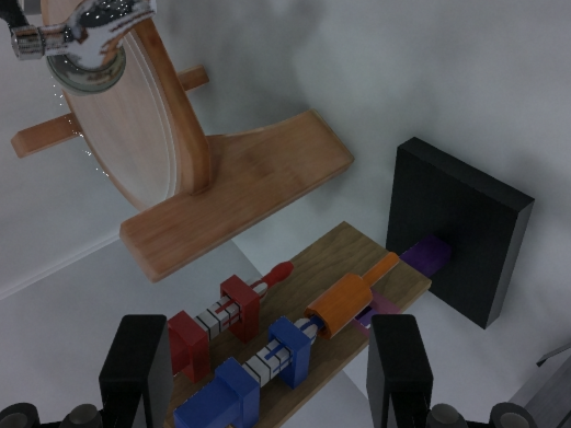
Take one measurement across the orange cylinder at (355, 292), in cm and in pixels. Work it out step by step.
True span: about 1.5 cm
Edge pixels: (341, 277), (367, 305)
Span in pixels = sqrt((367 - 341)^2 + (305 - 277)^2) = 38 px
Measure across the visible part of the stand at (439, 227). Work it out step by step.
True span: about 7.1 cm
Edge pixels: (391, 202), (515, 266)
Span in pixels = sqrt((515 - 391)^2 + (266 - 202)^2) = 140 px
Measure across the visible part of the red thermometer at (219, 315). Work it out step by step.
True span: about 1.0 cm
Edge pixels: (212, 305), (227, 327)
Span in pixels = sqrt((227 - 212)^2 + (327 - 305)^2) = 27 px
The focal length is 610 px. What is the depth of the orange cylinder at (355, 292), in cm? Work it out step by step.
Depth = focal length * true span / span in pixels = 610 * 1.5 / 38 = 24.1 cm
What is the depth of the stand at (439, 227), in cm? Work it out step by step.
Depth = focal length * true span / span in pixels = 610 * 7.1 / 140 = 30.9 cm
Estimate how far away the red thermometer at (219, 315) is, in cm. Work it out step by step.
Depth = focal length * true span / span in pixels = 610 * 1.0 / 27 = 22.6 cm
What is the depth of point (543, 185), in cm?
27.2
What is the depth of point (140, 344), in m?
0.11
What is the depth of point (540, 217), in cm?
28.0
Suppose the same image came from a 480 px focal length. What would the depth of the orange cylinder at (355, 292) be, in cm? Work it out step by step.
Depth = focal length * true span / span in pixels = 480 * 1.5 / 38 = 18.9 cm
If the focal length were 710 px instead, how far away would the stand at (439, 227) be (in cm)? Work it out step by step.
Depth = focal length * true span / span in pixels = 710 * 7.1 / 140 = 36.0 cm
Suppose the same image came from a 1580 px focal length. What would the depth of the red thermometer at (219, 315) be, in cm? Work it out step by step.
Depth = focal length * true span / span in pixels = 1580 * 1.0 / 27 = 58.5 cm
